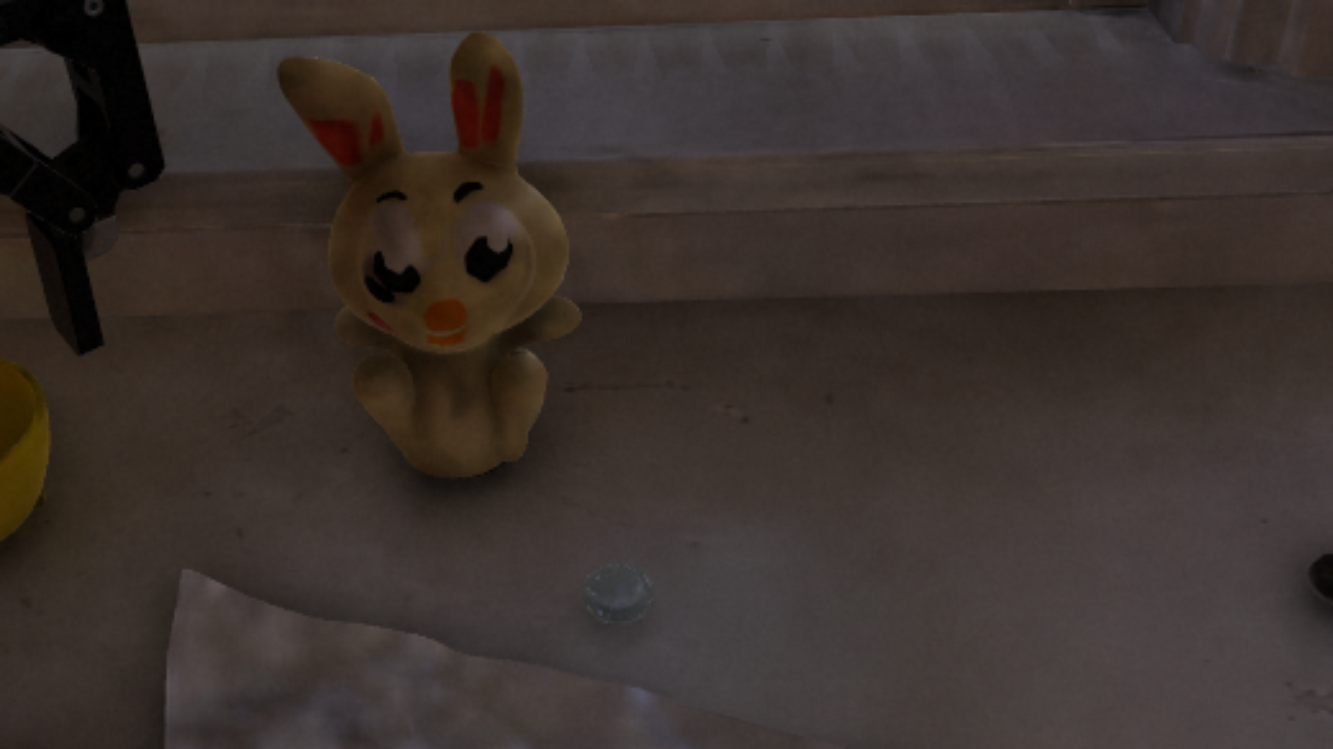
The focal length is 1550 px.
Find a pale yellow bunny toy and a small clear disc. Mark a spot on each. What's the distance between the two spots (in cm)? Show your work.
Pale yellow bunny toy: at (429, 291), depth ≈ 38.0 cm
Small clear disc: at (621, 604), depth ≈ 38.4 cm
Gap across the image ≈ 9.1 cm
Depth gap = 38.4 − 38.0 = 0.4 cm
Distance = √(gap across the image² + depth gap²) = √(9.1² + 0.4²) = 9.1 cm
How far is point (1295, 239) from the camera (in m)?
0.480
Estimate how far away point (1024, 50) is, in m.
0.476
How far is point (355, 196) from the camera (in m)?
0.393
